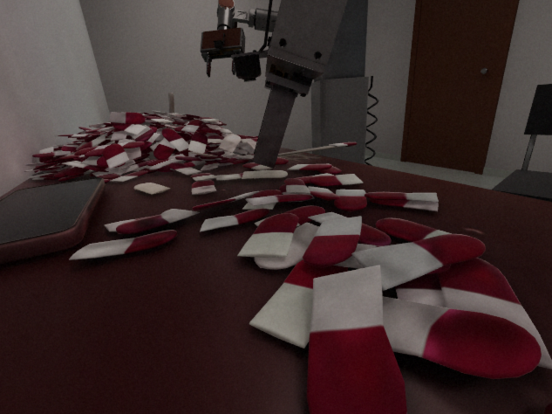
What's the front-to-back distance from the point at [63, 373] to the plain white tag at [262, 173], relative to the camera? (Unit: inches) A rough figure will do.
about 8 in
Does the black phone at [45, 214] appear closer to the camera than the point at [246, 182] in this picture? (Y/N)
Y
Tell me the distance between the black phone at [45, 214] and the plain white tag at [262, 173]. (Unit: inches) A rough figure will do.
about 8 in
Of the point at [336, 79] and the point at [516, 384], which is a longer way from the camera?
the point at [336, 79]
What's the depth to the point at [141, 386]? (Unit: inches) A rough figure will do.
about 3 in
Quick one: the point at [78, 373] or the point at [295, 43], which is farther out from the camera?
the point at [295, 43]
